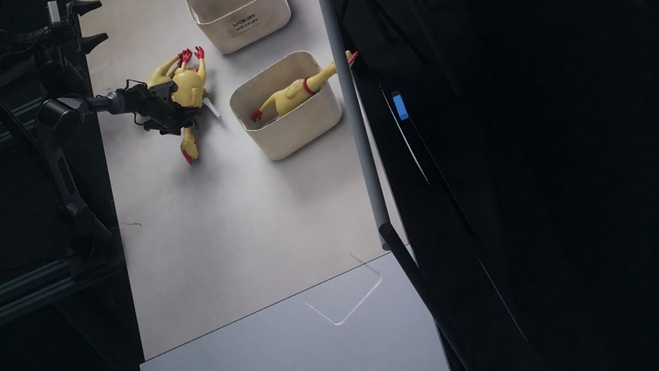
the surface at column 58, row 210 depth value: 4.51 metres
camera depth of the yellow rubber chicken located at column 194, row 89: 4.73 metres
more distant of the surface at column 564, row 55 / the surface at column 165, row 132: The surface at column 564, row 55
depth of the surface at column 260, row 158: 4.61 metres
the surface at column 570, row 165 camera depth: 5.18 metres
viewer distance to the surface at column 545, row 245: 5.05 metres
